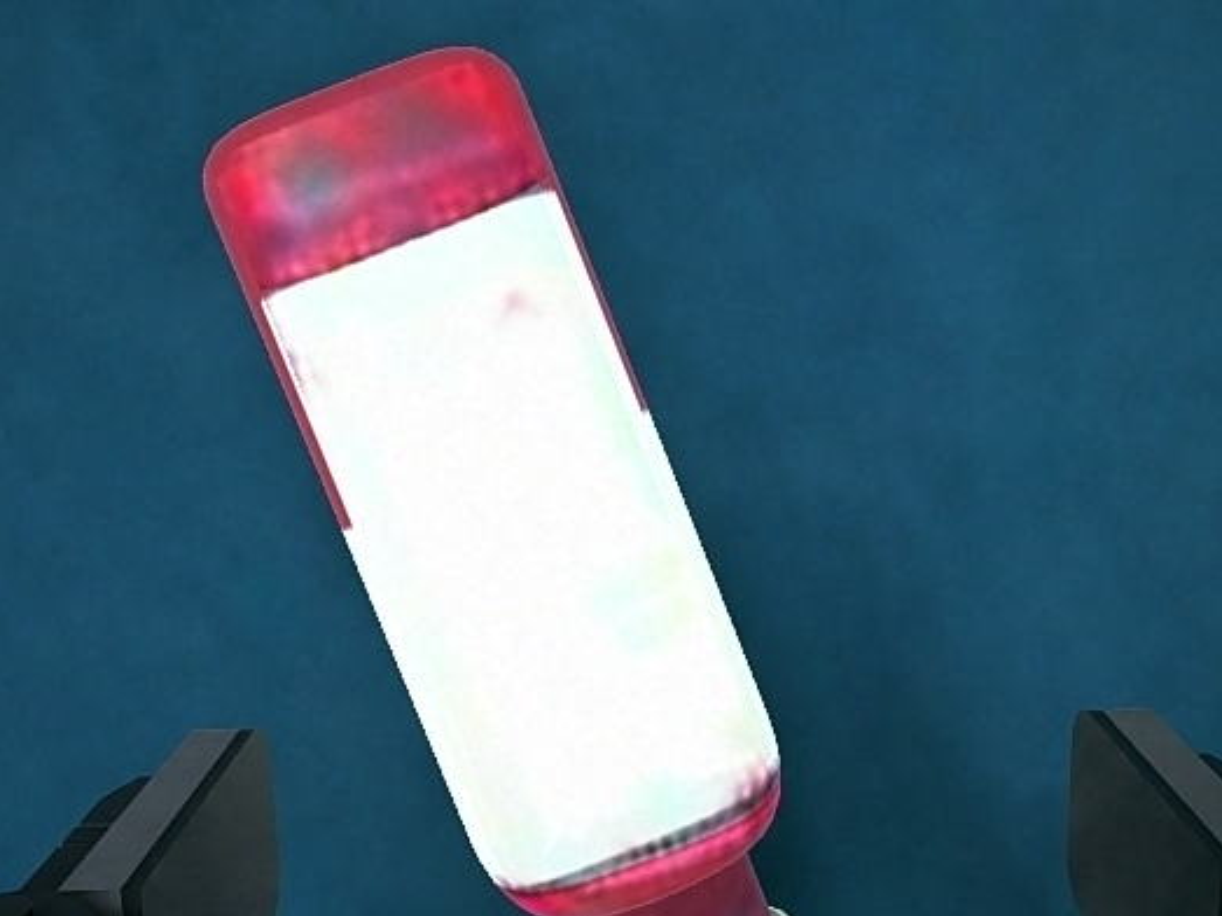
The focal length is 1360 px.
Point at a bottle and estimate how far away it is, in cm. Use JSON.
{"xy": [459, 463], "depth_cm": 22.6}
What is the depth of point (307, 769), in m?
0.290
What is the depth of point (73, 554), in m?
0.289
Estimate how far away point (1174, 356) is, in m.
0.278
